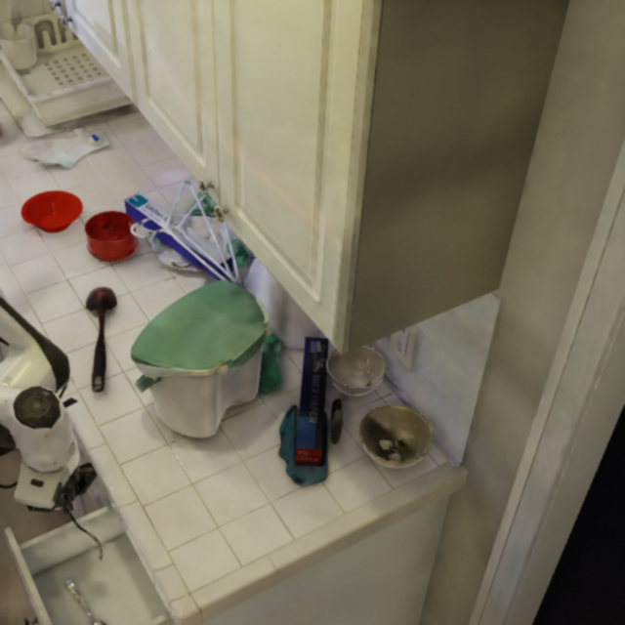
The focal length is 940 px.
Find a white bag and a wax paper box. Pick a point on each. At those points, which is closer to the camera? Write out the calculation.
White bag: pixel (33, 149), depth ~ 257.9 cm
Wax paper box: pixel (314, 378), depth ~ 195.1 cm
Comparison: 195.1 < 257.9
Closer: wax paper box
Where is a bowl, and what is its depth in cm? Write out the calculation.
Position in the image: (367, 365)
Edge pixels: (328, 374), (386, 367)
Apparent size = sqrt((386 - 328)**2 + (374 - 367)**2) = 58 px
True size ~ 12.7 cm
Distance = focal length * true size / apparent size = 940 * 12.7 / 58 = 205.8 cm
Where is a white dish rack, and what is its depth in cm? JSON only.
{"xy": [84, 93], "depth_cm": 262.4}
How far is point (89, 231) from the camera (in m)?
2.284
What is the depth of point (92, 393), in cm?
197.4
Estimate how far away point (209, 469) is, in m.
1.846
